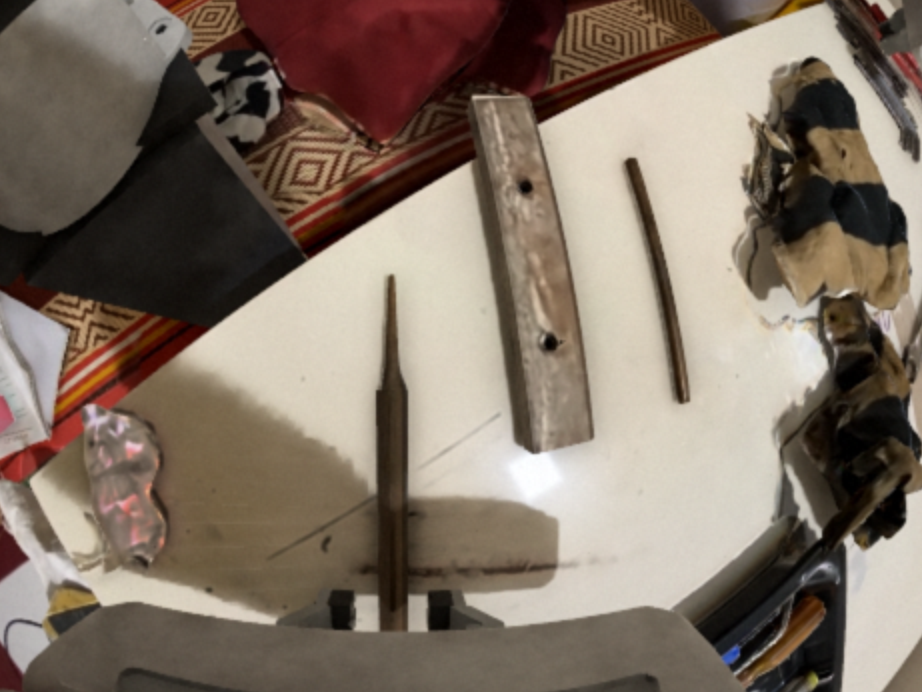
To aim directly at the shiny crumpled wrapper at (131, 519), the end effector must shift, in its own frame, up.
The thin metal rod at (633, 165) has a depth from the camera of 0.196 metres.
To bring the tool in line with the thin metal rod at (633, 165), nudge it right.
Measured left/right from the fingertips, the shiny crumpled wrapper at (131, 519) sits 0.128 metres to the left.
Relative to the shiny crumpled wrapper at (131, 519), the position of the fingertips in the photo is lower.
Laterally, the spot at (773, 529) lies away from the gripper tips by 0.232 metres to the right.
